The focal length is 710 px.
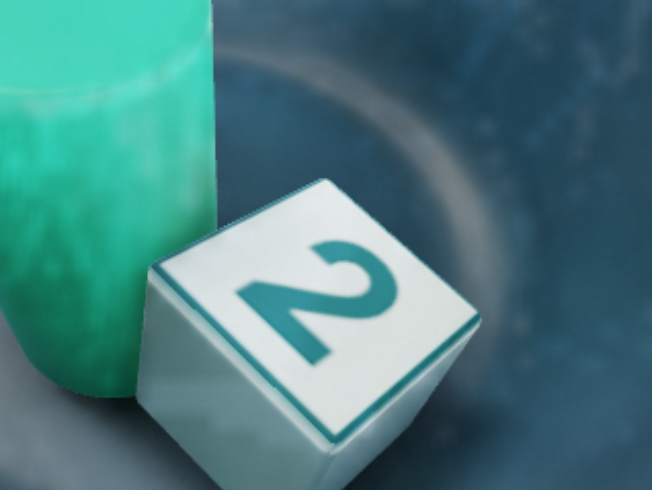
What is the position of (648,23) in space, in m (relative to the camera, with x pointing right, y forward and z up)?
(0.052, 0.113, 0.035)

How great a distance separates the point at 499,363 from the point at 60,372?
0.217 feet

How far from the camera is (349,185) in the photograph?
139 mm

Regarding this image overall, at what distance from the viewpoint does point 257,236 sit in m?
0.088

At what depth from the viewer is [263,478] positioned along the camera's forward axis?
85 millimetres

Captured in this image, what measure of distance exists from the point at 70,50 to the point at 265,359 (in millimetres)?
34

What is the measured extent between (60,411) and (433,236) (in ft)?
0.231

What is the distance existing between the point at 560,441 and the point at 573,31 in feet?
0.241

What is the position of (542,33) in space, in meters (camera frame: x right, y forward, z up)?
(0.039, 0.129, 0.037)

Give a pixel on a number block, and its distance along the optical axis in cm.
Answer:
[281,312], 8.1 cm

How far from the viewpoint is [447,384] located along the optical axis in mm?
115

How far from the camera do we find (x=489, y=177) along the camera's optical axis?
136mm

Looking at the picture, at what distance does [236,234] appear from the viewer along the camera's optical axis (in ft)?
0.288

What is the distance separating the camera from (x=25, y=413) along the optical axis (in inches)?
4.20

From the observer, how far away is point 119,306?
8.7 centimetres
